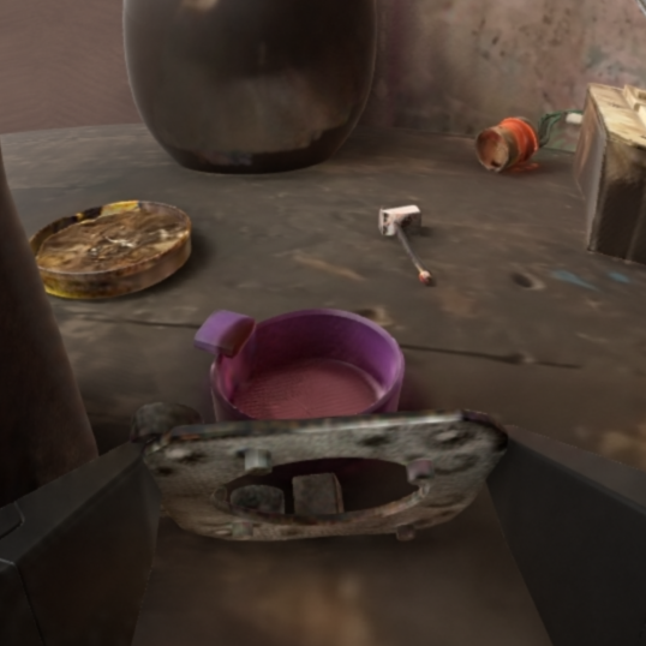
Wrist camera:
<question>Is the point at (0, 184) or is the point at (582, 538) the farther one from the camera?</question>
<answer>point at (0, 184)</answer>
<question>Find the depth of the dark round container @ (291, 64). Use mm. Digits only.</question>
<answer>295</answer>
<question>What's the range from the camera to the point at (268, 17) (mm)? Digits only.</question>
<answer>279</answer>
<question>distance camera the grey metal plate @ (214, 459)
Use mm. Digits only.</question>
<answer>90</answer>
